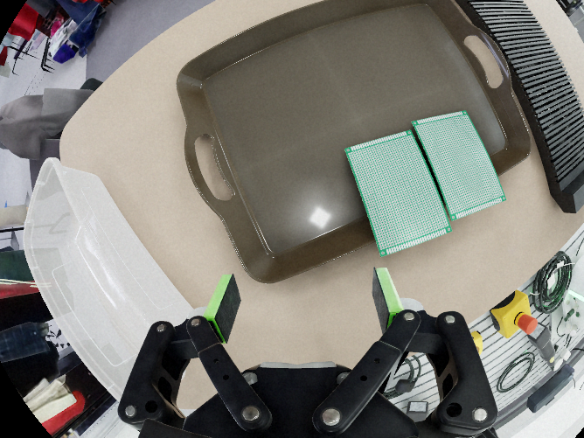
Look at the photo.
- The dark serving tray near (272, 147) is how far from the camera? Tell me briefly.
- It's 262 mm away.
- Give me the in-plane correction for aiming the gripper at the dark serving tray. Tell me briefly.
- 40 mm left and 60 mm up in the gripper frame.
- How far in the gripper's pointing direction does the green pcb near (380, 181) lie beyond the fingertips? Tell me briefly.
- 107 mm forward.
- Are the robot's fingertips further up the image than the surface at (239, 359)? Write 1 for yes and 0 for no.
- 1.
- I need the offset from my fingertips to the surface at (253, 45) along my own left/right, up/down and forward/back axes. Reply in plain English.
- 69 mm left, 188 mm up and 179 mm forward to reach the surface at (253, 45).
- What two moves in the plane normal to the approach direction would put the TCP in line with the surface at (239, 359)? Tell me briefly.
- That's 98 mm left and 204 mm down.
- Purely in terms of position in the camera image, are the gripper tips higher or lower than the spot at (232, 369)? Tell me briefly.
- The gripper tips are higher in the camera image.
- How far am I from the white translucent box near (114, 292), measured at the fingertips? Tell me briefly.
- Close to 354 mm.
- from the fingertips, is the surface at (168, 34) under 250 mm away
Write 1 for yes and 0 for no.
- 0
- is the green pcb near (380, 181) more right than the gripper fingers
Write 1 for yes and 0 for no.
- 1
